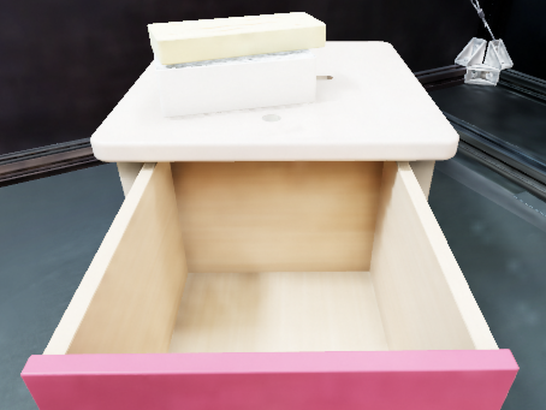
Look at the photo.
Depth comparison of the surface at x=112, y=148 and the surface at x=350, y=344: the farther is the surface at x=350, y=344.
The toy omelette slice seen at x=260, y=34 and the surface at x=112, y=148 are 8 centimetres apart.
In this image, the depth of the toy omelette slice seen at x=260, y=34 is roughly 19 centimetres.
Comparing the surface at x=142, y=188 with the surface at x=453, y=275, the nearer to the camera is the surface at x=453, y=275.
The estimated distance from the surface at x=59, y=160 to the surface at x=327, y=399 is 33 centimetres.
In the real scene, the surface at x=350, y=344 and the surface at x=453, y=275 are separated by 9 centimetres, point to point.
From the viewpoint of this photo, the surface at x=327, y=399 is 11 centimetres away.
